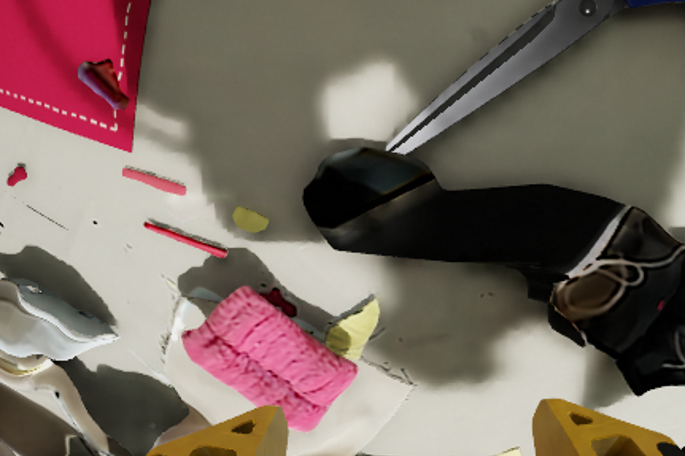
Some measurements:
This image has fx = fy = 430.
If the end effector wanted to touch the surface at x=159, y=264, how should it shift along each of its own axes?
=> 12.2 centimeters to the left, 1.8 centimeters down, 8.8 centimeters forward
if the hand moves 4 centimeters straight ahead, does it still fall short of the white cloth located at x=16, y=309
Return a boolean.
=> True
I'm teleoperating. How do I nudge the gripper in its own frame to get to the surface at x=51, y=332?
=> 19.6 centimeters to the left, 4.9 centimeters down, 5.7 centimeters forward
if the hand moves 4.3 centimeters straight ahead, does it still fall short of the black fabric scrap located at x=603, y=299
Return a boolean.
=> True
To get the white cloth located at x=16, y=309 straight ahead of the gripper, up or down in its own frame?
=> Down
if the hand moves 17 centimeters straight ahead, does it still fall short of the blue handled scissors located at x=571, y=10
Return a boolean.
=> False
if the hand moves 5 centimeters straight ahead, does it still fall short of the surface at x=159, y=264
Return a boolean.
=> True
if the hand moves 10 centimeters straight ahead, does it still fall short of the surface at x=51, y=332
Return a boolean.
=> False
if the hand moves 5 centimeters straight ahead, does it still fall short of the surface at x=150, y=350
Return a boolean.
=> True
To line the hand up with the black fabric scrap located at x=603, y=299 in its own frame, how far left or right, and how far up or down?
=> 8.4 centimeters to the right, 1.3 centimeters down
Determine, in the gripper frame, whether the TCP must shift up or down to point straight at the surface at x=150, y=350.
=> Down
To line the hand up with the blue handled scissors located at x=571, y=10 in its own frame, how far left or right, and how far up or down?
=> 5.5 centimeters to the right, 9.7 centimeters up
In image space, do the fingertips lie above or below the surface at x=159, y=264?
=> Below
